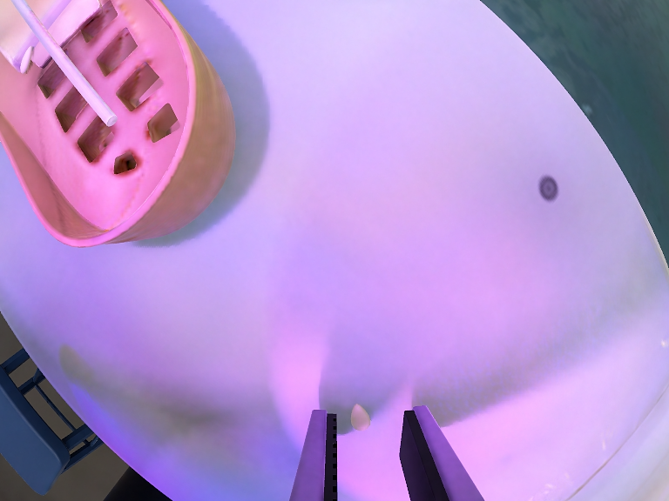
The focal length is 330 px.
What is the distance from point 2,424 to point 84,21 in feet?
3.014

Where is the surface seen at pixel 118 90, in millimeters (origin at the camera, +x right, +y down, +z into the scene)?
(-66, -49, 79)

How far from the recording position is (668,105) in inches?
5.54

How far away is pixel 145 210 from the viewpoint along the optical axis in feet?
0.212

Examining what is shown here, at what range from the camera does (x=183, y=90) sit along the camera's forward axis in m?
0.079

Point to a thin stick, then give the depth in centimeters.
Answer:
[54,53], 6.9 centimeters

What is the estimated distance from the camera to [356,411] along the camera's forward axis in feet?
0.339

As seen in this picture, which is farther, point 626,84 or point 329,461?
point 626,84

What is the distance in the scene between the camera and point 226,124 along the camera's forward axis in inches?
3.39

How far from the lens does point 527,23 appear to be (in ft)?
0.452

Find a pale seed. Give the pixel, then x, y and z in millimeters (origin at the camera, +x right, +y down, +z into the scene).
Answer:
[363, 418], at (10, 57, 103)

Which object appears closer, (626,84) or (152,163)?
(152,163)

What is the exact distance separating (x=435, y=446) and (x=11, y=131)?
0.173 metres

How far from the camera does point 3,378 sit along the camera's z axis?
0.435 m

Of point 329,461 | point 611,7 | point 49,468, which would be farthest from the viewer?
point 49,468

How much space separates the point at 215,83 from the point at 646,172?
9.66 inches

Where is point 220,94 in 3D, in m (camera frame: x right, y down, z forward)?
(-0.032, -0.044, 0.083)

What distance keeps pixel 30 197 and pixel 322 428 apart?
10.8 cm

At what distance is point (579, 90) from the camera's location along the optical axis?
14.1 cm
